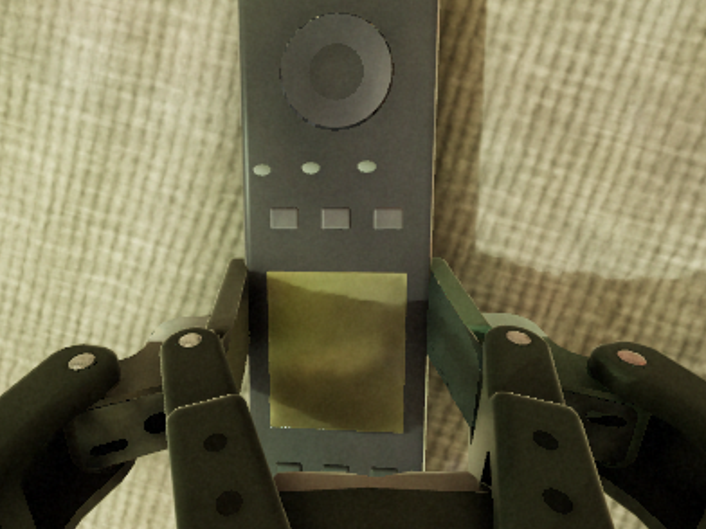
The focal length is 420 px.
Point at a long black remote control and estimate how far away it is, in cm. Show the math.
Pixel: (332, 213)
Opposite edges: (241, 182), (434, 182)
Apparent size = 434 − 241 = 193 px
Real size ≈ 5.1 cm
Distance from the camera = focal length × real size ÷ apparent size = 420 × 5.1 ÷ 193 = 11.1 cm
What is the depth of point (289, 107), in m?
0.111
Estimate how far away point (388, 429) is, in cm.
12.0
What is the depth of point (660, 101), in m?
0.129
